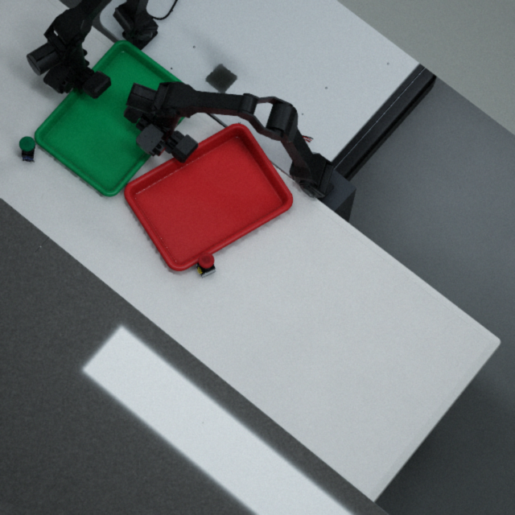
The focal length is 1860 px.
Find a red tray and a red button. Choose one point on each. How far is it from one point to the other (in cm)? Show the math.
Red tray: pixel (232, 208), depth ≈ 443.4 cm
Red button: pixel (204, 268), depth ≈ 433.6 cm
Difference in the image plane ≈ 15.5 cm
Depth difference = 443.4 - 433.6 = 9.8 cm
Straight-line distance = sqrt(difference in the image plane^2 + depth difference^2) = sqrt(15.5^2 + 9.8^2) = 18.3 cm
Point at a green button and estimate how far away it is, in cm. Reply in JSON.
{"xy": [24, 143], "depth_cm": 439.2}
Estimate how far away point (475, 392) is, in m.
5.08
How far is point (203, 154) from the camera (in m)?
4.47
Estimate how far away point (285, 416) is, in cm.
428.6
